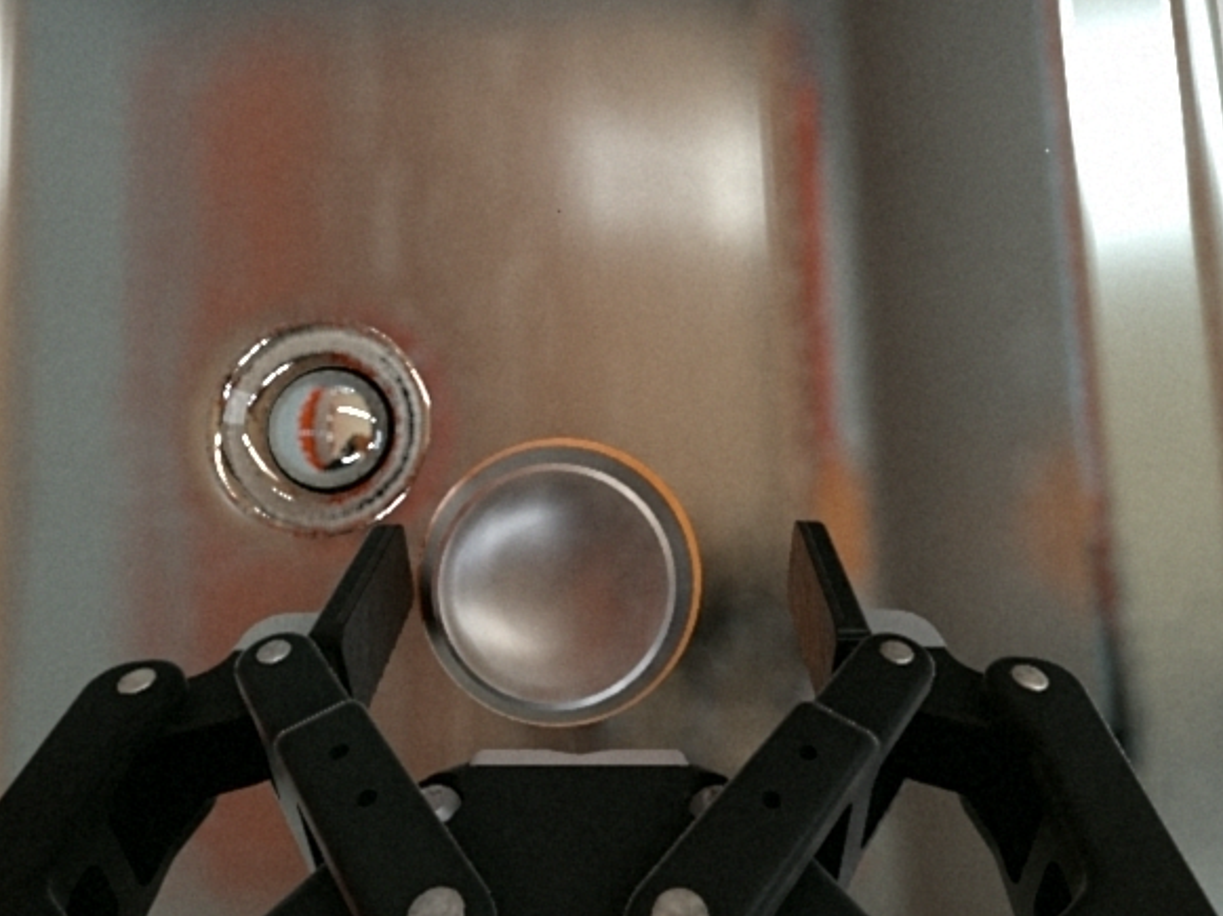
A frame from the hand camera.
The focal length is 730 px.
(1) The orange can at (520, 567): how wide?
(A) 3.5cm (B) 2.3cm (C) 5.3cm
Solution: C
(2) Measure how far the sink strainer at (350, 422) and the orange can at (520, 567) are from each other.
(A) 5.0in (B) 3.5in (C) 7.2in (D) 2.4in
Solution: A
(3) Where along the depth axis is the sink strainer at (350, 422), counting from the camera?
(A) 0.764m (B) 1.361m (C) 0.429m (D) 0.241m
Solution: D
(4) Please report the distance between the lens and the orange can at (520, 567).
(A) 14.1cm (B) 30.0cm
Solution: A
